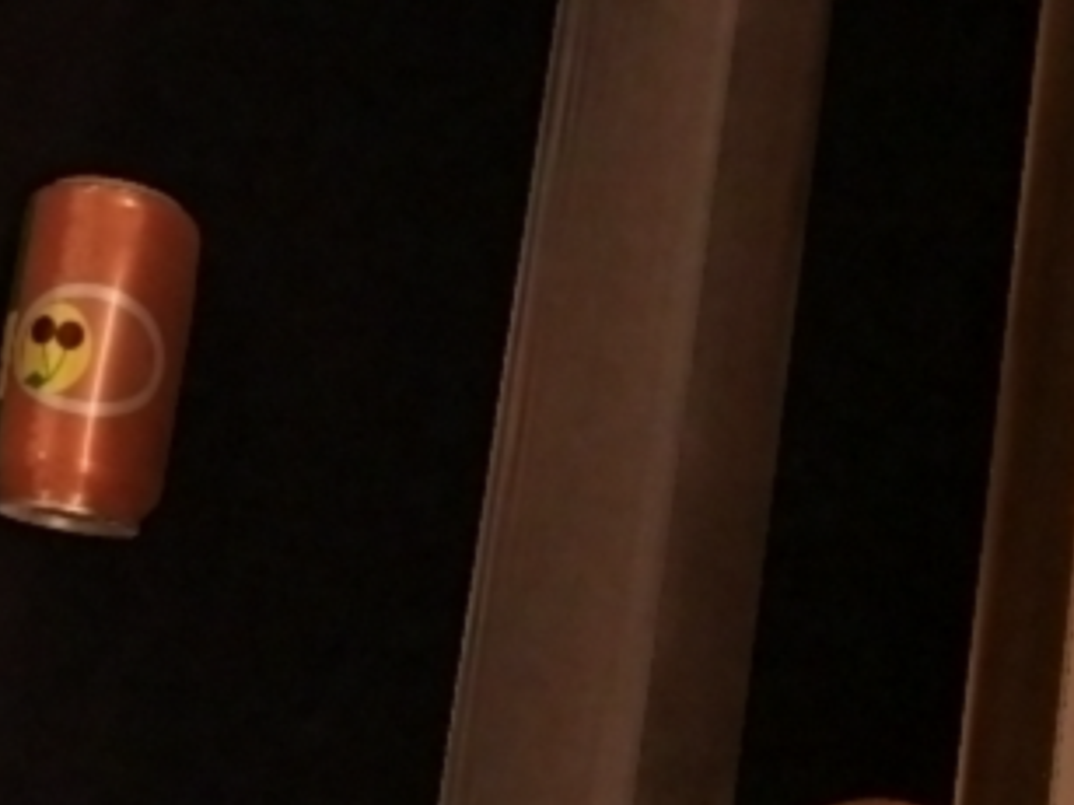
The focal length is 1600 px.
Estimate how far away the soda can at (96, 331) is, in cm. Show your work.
True size ≈ 13.4 cm
Opposite edges: (63, 531), (122, 178)
Size in pixels = √((122 − 63)² + (531 − 178)²) = 358 px
Distance from the camera = focal length × true size / size in pixels = 1600 × 13.4 / 358 = 59.9 cm
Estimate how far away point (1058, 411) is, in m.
0.16
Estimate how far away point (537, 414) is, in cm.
37.7
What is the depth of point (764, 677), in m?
0.40
